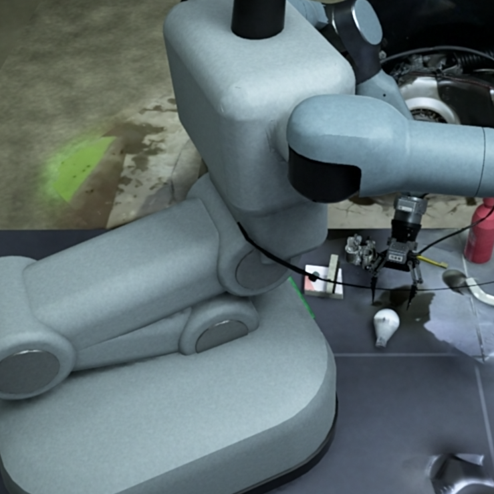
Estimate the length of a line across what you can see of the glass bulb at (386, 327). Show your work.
Real span ~ 7.3 cm
Opposite edges: (386, 309), (386, 341)
Span in the image = 341 - 309 = 32 px
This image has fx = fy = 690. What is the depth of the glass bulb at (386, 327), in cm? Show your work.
Distance = focal length * real span / span in the image = 690 * 7.3 / 32 = 157.4 cm
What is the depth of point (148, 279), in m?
1.091
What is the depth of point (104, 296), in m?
1.077
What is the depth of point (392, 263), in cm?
154.4
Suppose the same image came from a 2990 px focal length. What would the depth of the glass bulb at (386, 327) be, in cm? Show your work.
Distance = focal length * real span / span in the image = 2990 * 7.3 / 32 = 682.1 cm
